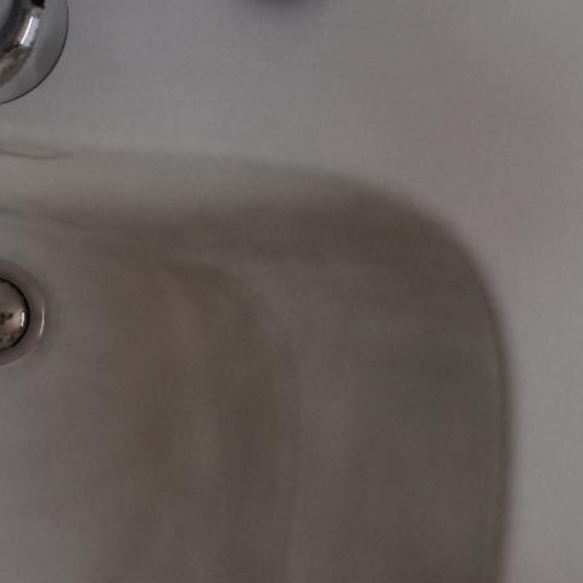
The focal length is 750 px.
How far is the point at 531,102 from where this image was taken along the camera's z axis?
22.8 cm

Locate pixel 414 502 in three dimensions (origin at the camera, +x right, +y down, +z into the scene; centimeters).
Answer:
(4.5, 7.7, 27.2)

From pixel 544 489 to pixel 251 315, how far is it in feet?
0.483

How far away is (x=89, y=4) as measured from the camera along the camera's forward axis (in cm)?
22.2

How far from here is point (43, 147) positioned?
0.760ft

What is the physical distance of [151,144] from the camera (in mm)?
226

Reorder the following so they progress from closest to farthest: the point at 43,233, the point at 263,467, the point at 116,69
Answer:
the point at 116,69, the point at 263,467, the point at 43,233

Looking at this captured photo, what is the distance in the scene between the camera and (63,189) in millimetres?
298

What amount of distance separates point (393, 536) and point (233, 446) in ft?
0.297

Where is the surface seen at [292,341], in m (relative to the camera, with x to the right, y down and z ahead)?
(0.000, 0.022, 0.321)

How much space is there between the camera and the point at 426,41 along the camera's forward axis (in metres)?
0.226

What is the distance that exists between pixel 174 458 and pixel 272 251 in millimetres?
112

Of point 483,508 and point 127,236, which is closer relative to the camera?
point 483,508

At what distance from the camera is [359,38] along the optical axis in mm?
225

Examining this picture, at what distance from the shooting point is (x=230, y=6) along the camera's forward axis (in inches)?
8.81

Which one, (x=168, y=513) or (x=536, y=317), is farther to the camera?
(x=168, y=513)

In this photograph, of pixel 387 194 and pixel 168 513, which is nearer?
pixel 387 194

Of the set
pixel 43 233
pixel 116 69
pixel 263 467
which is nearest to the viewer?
pixel 116 69

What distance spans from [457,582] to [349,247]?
122 mm

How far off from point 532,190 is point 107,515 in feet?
0.801

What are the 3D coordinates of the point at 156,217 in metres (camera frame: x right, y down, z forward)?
(-0.058, -0.032, 0.320)

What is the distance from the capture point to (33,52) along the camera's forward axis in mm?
207

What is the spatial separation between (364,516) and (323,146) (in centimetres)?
14.9
